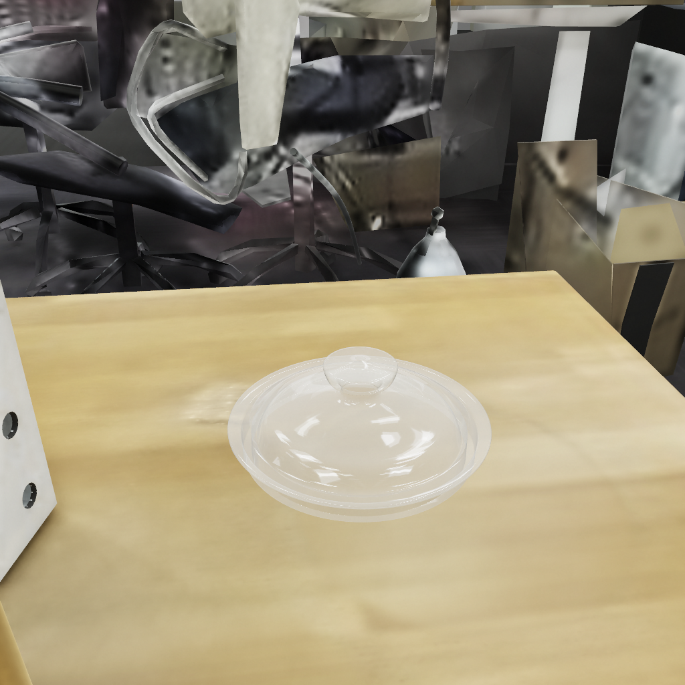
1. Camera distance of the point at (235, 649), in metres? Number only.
0.191
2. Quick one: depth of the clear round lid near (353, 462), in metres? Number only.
0.233
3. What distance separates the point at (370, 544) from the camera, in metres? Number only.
0.224
